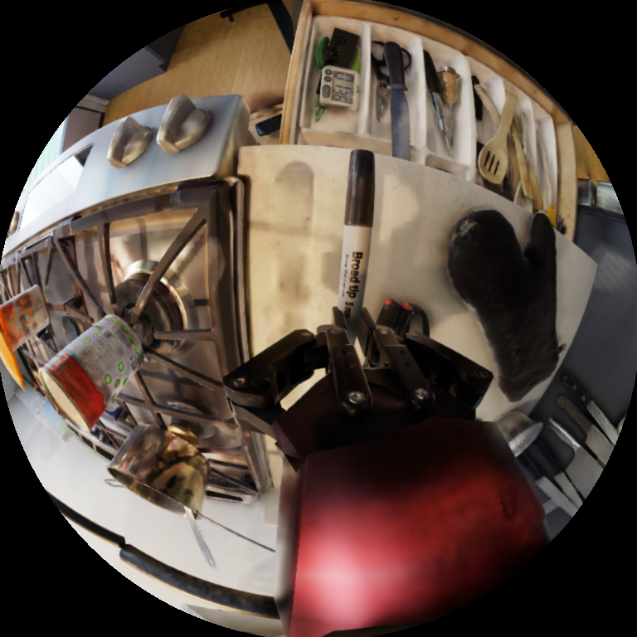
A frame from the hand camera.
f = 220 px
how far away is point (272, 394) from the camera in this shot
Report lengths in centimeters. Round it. It's roughly 8 cm from the lens.
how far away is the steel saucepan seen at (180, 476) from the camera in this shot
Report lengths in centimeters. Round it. It's roughly 21 cm from the lens.
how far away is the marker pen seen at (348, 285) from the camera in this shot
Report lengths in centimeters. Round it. It's roughly 15 cm from the lens.
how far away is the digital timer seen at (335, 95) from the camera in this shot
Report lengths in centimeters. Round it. It's roughly 22 cm from the lens.
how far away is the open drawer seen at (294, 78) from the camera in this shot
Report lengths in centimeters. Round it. It's roughly 16 cm from the lens.
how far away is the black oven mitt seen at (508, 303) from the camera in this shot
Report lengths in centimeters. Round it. It's roughly 18 cm from the lens.
